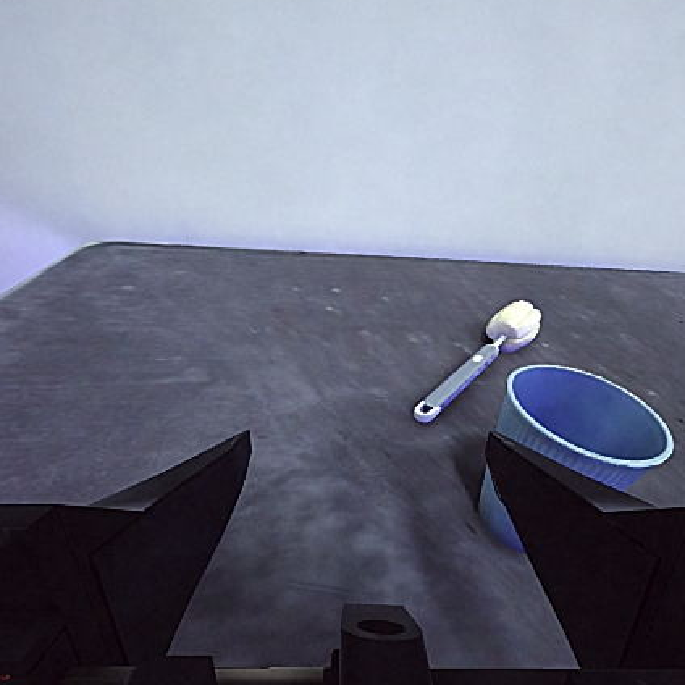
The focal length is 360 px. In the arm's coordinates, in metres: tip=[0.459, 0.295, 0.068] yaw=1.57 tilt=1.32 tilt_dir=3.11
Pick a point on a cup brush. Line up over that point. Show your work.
Cup brush: at (524, 317)
Going straight down, the gripper lands at: (343, 593)
Error right in the picture ≈ 0.214 m
Error up in the picture ≈ 0.313 m
Picture right, in the arm's axes = (cos(yaw), sin(yaw)) = (cos(1.57), sin(1.57)) = (0.001, 1.000)
Picture up, in the arm's axes = (-sin(yaw), cos(yaw)) = (-1.000, 0.001)
Move = error right × picture right + error up × picture up = 0.214 × (0.001, 1.000) + 0.313 × (-1.000, 0.001) = (-0.313, 0.214) m
Target = tip + move = (0.459, 0.295) + (-0.313, 0.214) = (0.146, 0.509) m
Length of the move = √((-0.313)² + 0.214²) = 0.379 m
Already lined up (within 0.02 m)? 0.379 ≥ 0.02, so no
